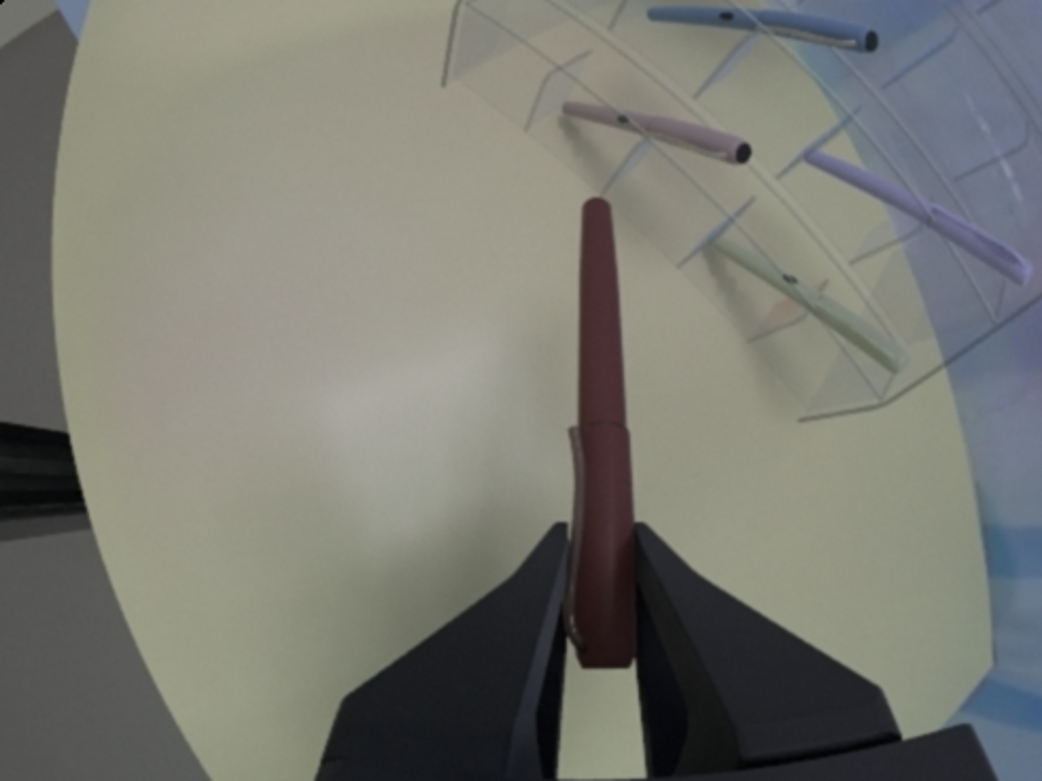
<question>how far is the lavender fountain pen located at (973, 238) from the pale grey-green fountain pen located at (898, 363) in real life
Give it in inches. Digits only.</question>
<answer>2.8</answer>
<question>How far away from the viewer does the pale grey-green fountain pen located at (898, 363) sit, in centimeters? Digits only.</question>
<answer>20.2</answer>
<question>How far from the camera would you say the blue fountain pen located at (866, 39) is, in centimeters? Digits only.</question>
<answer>12.7</answer>
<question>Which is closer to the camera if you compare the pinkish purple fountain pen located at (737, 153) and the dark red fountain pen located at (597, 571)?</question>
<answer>dark red fountain pen</answer>
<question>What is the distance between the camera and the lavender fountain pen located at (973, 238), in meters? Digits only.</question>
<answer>0.168</answer>
